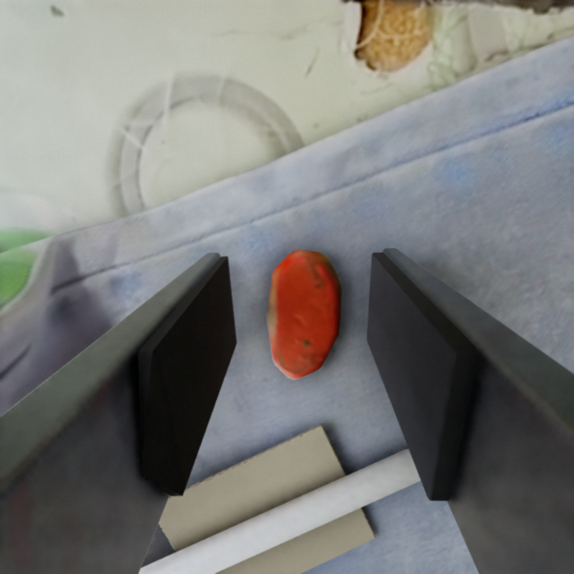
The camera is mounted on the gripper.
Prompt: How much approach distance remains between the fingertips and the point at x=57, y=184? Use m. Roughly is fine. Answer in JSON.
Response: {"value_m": 0.02}

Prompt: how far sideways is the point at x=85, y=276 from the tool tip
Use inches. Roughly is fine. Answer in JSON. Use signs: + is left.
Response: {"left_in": 3}

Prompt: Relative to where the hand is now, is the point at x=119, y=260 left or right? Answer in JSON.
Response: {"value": "left"}

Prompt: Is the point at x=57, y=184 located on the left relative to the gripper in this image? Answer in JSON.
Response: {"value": true}

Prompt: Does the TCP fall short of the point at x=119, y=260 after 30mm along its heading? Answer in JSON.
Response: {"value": false}

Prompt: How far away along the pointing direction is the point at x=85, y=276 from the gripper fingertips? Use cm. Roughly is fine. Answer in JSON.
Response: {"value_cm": 1}

